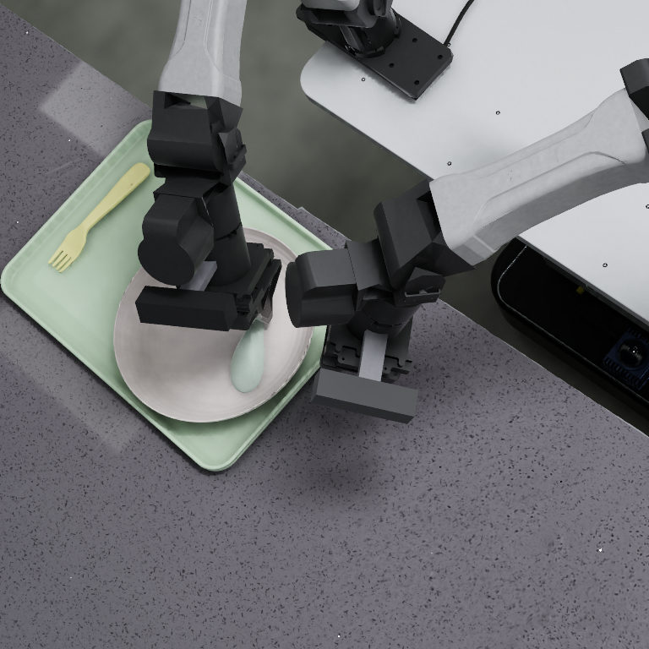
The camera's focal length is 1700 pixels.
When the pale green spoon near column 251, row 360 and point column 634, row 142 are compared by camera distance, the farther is the pale green spoon near column 251, row 360.
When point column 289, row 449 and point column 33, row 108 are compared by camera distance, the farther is point column 33, row 108.
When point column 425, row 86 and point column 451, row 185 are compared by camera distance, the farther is point column 425, row 86.
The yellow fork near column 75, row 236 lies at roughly 1.87 meters from the camera.
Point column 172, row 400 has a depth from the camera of 1.76 meters.
